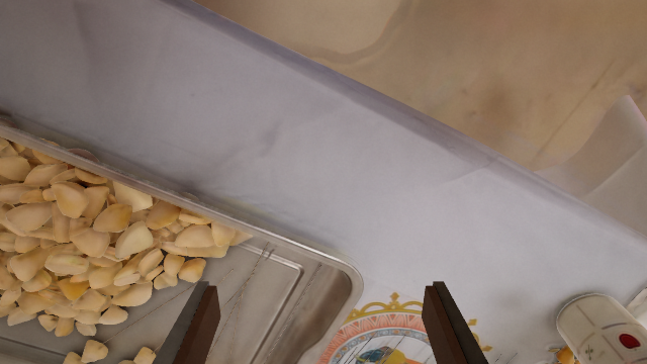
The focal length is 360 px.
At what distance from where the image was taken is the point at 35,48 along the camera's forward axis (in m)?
0.336

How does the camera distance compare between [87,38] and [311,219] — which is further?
[311,219]

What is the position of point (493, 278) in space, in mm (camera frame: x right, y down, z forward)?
(216, 122, 459)

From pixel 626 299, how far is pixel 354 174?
407 millimetres

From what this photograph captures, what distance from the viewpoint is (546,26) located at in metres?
1.062

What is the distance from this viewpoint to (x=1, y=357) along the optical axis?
1.629ft

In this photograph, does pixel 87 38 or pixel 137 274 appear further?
pixel 137 274

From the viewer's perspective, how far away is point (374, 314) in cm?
48.3

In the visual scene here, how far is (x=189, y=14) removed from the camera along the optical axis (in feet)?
1.102

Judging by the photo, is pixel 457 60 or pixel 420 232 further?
pixel 457 60

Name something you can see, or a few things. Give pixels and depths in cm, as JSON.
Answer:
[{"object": "food slice", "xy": [108, 221], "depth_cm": 35.0}, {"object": "food chunk", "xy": [29, 214], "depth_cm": 34.1}]

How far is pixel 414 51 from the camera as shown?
1.087 meters

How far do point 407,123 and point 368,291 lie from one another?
0.221 m

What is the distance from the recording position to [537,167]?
4.112 feet

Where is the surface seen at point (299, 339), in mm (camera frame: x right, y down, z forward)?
(-30, 202, 465)

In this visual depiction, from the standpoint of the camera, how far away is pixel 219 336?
478mm

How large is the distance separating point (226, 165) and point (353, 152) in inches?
5.35

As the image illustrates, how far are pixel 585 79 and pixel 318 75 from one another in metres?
1.138
